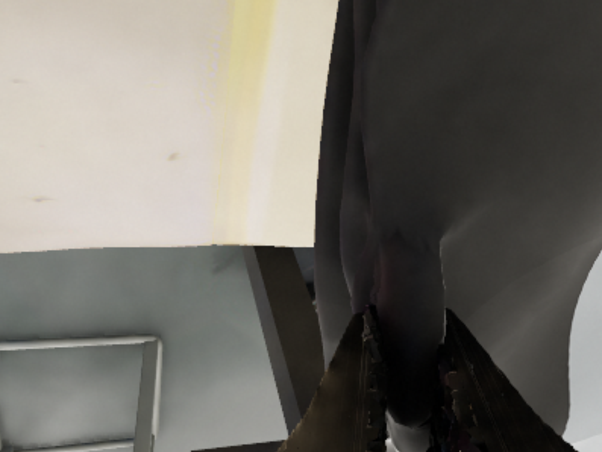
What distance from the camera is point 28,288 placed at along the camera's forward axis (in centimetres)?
116.4

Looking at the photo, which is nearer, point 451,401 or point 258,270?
point 451,401

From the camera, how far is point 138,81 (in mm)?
260

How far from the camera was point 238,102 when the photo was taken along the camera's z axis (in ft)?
0.901

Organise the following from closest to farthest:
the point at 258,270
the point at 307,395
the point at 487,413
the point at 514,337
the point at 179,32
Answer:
the point at 487,413 < the point at 514,337 < the point at 179,32 < the point at 307,395 < the point at 258,270

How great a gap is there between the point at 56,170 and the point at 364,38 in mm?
227

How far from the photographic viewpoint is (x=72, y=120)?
26.4 cm

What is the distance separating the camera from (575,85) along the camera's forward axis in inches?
3.34

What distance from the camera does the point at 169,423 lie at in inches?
56.54

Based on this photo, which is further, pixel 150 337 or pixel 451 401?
pixel 150 337

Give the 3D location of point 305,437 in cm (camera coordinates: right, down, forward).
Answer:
(0.1, 2.2, 6.1)

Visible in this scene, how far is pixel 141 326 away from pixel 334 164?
4.066 feet

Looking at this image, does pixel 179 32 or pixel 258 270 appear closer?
pixel 179 32

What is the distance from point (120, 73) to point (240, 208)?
0.085m

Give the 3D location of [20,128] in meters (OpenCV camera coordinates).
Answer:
(-0.115, -0.040, 0.262)

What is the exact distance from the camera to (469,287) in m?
0.099

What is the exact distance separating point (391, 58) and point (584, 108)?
3.5cm

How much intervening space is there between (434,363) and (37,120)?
0.228 m

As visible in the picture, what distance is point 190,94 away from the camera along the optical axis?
10.54 inches

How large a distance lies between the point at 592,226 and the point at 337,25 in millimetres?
66

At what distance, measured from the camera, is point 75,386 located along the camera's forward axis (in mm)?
1312

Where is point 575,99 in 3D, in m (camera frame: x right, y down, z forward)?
(0.041, -0.019, 0.087)

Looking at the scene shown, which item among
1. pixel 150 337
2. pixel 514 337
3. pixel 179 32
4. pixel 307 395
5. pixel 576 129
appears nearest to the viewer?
pixel 576 129
